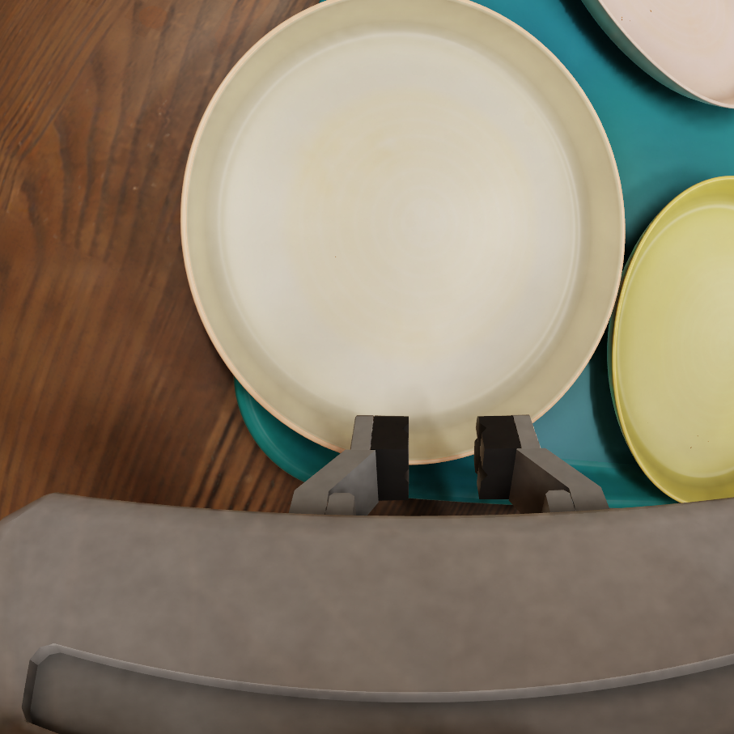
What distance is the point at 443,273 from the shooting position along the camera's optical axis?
206mm

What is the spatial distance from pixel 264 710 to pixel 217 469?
0.16 m

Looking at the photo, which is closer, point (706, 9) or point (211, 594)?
point (211, 594)

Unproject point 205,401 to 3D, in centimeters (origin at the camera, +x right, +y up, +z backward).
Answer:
(-6.7, -1.4, -20.9)

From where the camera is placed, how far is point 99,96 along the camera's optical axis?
17.8cm

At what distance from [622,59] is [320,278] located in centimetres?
19.8

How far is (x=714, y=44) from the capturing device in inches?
8.71

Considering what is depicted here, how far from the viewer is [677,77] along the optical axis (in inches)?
8.66

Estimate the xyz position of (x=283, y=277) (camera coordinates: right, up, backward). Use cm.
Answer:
(-3.0, 3.2, -18.6)

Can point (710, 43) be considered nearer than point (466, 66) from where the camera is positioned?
No

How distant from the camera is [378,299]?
0.653 ft

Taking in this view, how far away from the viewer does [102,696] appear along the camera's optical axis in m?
0.06

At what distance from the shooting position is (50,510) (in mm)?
96

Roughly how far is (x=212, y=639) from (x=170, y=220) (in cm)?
16.7

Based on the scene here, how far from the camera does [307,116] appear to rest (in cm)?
17.7

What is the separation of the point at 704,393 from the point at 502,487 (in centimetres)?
19.0

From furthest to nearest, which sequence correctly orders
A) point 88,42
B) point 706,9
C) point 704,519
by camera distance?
point 706,9 > point 88,42 > point 704,519

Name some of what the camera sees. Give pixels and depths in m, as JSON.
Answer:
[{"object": "cream plate", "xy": [367, 284], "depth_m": 0.197}, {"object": "yellow plate", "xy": [702, 383], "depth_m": 0.245}]
